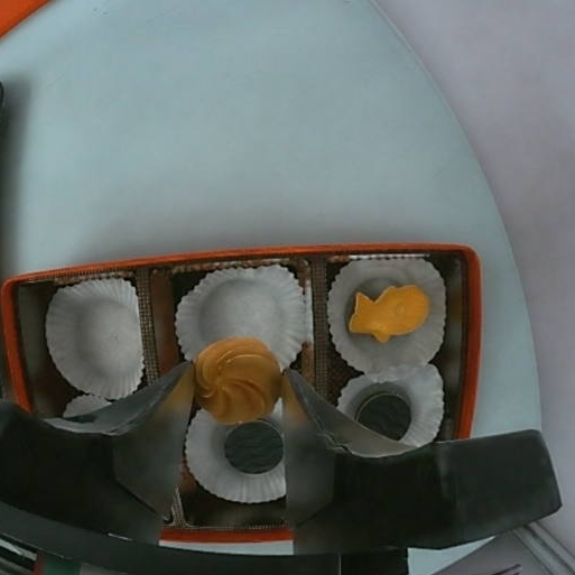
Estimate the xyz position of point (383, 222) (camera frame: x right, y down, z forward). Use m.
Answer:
(0.075, -0.050, 0.245)

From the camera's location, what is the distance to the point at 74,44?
0.215 m

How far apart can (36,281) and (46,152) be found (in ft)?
0.423

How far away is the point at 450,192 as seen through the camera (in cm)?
25.0

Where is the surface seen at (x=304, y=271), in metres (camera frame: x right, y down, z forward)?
(0.011, -0.010, 0.210)

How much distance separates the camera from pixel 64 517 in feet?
0.116

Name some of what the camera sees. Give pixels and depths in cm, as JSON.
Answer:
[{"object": "shallow orange container", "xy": [27, 15], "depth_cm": 20.0}, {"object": "white round paper liner", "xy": [83, 307], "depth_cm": 22.1}, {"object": "orange box", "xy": [476, 279], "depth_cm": 19.4}, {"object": "fish-shaped cookie", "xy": [401, 314], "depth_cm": 22.1}, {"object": "swirled cookie", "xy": [248, 389], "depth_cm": 13.1}]

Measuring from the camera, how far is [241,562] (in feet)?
0.066

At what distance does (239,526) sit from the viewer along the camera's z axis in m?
0.193

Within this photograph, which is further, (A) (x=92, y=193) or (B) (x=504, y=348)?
(B) (x=504, y=348)

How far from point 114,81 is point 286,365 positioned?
0.277 metres

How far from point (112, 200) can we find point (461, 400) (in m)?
0.300

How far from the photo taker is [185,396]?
0.395 feet

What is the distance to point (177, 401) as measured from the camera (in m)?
0.107

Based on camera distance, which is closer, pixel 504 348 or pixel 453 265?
pixel 453 265

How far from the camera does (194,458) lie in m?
0.219

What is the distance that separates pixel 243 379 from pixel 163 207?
6.19 inches

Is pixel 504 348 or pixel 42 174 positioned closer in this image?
pixel 42 174
